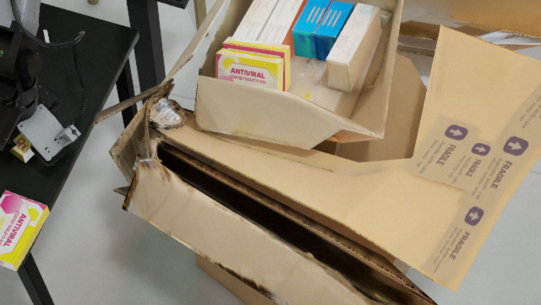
Checking: how far is point (6,4) from my camera right now (feet)?
Answer: 3.9
Guess how far point (246,303) is from the lens. Answer in feet.
Answer: 5.9
distance camera point (308,268)
Answer in feet.
Answer: 4.3
Please report the distance between the lens and the white medicine box near (355,35). Answer in feet.
Answer: 4.7
Estimate the true distance between point (254,38) and the yellow medicine box near (265,50). Answer in feet.
Answer: 0.2
What's the additional depth of point (413,18) compared with the yellow medicine box near (265,50) (feet)?
Answer: 2.0
i need the depth for point (270,184)
Answer in feet.
Answer: 4.3
